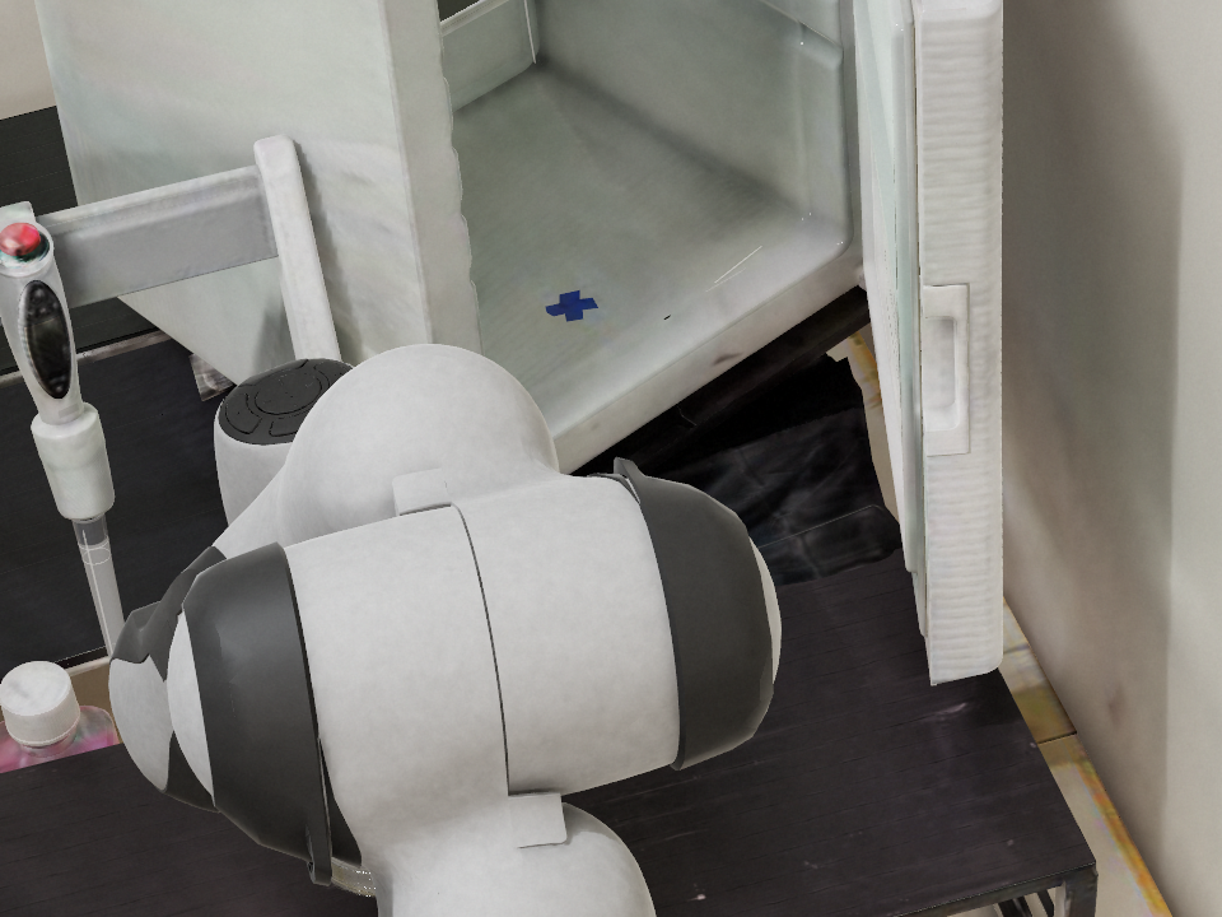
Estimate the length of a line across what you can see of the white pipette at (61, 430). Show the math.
Real size: about 3.5 cm
Opposite edges: (34, 438), (100, 421)
Apparent size = sqrt((100 - 34)^2 + (438 - 421)^2) = 68 px
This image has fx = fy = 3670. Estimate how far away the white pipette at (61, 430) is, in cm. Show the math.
Distance from the camera = focal length * real size / apparent size = 3670 * 3.5 / 68 = 188.9 cm
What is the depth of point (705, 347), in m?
2.09
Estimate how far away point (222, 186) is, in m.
1.90
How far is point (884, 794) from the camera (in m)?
1.93
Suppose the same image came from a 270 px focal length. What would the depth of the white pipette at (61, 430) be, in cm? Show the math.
Distance from the camera = focal length * real size / apparent size = 270 * 3.5 / 68 = 13.9 cm
